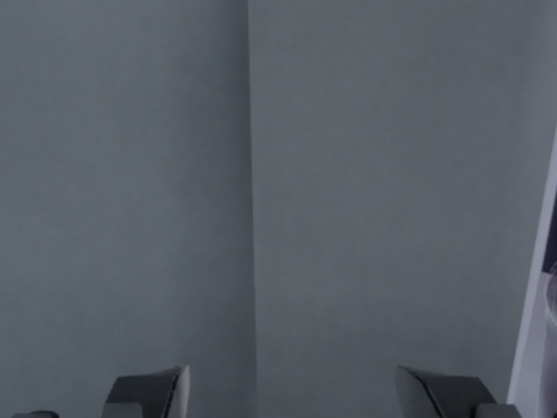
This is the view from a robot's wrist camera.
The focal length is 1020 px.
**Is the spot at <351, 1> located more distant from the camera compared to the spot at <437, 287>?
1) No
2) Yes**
1) No

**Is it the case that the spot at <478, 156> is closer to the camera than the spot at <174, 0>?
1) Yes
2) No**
1) Yes

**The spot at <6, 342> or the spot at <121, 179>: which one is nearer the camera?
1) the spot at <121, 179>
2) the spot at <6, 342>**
1) the spot at <121, 179>

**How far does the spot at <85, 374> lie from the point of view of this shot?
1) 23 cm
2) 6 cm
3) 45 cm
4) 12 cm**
3) 45 cm

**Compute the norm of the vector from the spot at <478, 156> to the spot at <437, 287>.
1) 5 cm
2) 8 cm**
1) 5 cm

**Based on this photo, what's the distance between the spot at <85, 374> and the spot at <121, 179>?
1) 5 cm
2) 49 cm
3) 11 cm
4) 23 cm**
3) 11 cm

